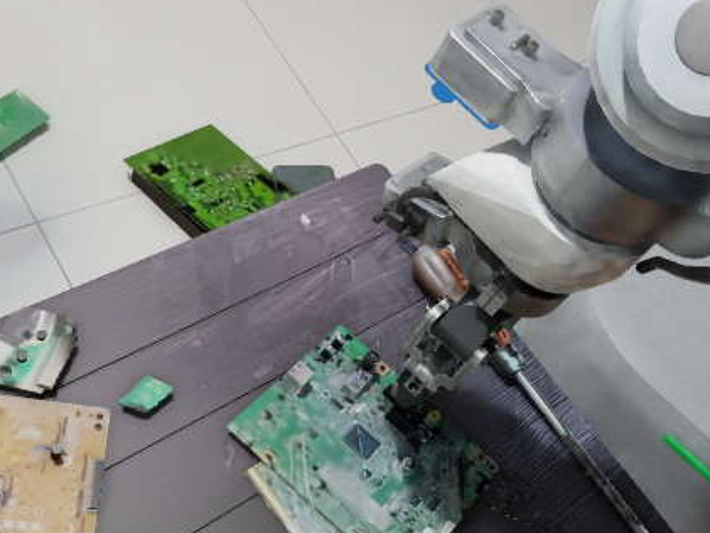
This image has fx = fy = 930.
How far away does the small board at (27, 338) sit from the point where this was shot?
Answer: 0.582 m.
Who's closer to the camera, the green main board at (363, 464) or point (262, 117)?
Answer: The green main board at (363, 464).
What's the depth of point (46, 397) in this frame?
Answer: 0.573 m.
